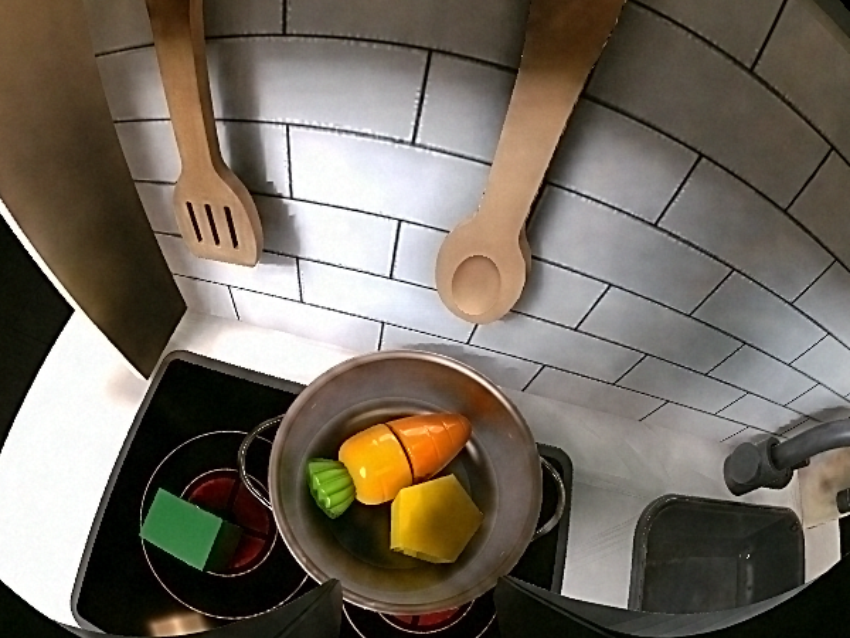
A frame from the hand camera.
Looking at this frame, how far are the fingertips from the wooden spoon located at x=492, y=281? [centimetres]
11.3 centimetres
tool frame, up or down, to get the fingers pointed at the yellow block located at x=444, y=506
down
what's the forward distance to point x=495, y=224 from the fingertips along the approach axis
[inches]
2.3 inches
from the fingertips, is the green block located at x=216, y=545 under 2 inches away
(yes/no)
no
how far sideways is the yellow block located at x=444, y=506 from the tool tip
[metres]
right 0.014 metres
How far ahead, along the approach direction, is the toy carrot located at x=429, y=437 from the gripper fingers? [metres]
0.088 metres
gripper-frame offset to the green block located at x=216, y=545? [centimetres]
left 8.9 centimetres, then down 3.0 centimetres, then forward 3.8 centimetres
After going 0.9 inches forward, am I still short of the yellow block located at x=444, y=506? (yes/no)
yes
